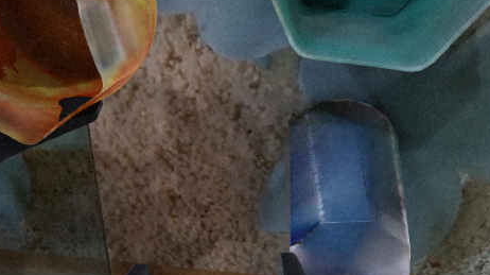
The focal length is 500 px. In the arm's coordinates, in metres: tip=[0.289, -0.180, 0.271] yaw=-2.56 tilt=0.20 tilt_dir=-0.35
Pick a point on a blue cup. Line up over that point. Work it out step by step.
Blue cup: at (330, 201)
Going straight down, the gripper lands at: (277, 16)
Error right in the picture: about 0.035 m
Error up in the picture: about -0.063 m
Picture right, in the arm's axes = (cos(yaw), sin(yaw)) = (cos(-2.56), sin(-2.56)) = (-0.836, -0.549)
Picture up, in the arm's axes = (-sin(yaw), cos(yaw)) = (0.549, -0.836)
Move = error right * picture right + error up * picture up = 0.035 * (-0.836, -0.549) + (-0.063) * (0.549, -0.836) = (-0.064, 0.033) m
Goal = tip + move = (0.289, -0.180) + (-0.064, 0.033) = (0.225, -0.147) m
Distance to move = sqrt((-0.064)^2 + 0.033^2) = 0.072 m
Lined up to begin with (within 0.02 m)? 0.072 >= 0.02, so no
